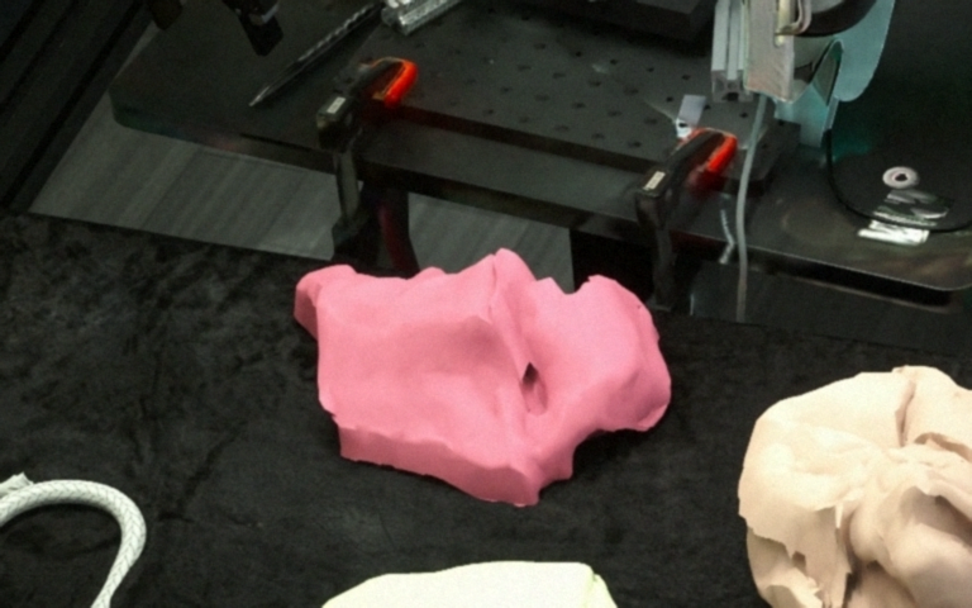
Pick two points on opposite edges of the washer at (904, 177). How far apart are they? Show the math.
Real size ≈ 2.3 cm
Endpoints: (883, 177), (920, 177)
Size in the image = 920 - 883 = 37 px
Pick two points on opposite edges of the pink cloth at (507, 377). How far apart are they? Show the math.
Real size ≈ 20.3 cm
Endpoints: (319, 396), (664, 362)
Size in the image = √((664 - 319)² + (396 - 362)²) = 347 px
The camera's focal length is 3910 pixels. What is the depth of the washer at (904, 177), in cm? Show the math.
Distance from the camera = focal length · real size / size in the image = 3910 · 2.3 / 37 = 243.1 cm
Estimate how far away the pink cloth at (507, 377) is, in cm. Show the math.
Distance from the camera = focal length · real size / size in the image = 3910 · 20.3 / 347 = 228.7 cm
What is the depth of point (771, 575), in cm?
215.9
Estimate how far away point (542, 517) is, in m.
2.24
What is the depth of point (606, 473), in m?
2.26
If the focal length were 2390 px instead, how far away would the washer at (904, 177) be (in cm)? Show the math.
Distance from the camera = focal length · real size / size in the image = 2390 · 2.3 / 37 = 148.6 cm
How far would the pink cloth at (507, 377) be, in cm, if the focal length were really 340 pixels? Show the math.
Distance from the camera = focal length · real size / size in the image = 340 · 20.3 / 347 = 19.9 cm
